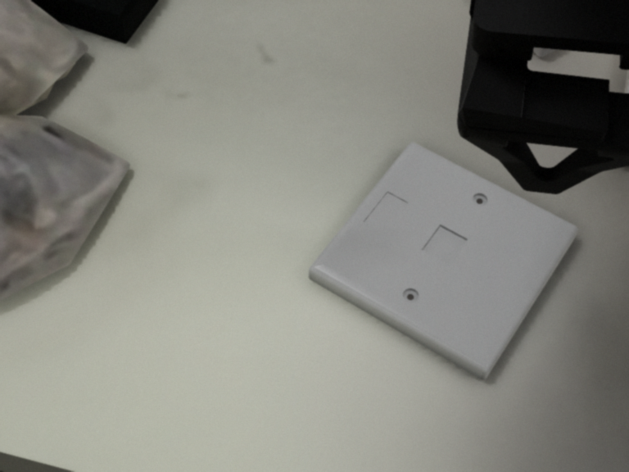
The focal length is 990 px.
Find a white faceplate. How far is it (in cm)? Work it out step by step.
Position in the image: (451, 298)
Edge pixels: (360, 204), (532, 305)
Size in pixels = √((532 − 360)² + (305 − 204)²) = 199 px
True size ≈ 8.8 cm
Depth = focal length × true size / size in pixels = 990 × 8.8 / 199 = 43.8 cm
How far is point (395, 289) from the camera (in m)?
0.421
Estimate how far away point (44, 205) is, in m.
0.434
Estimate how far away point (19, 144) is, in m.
0.448
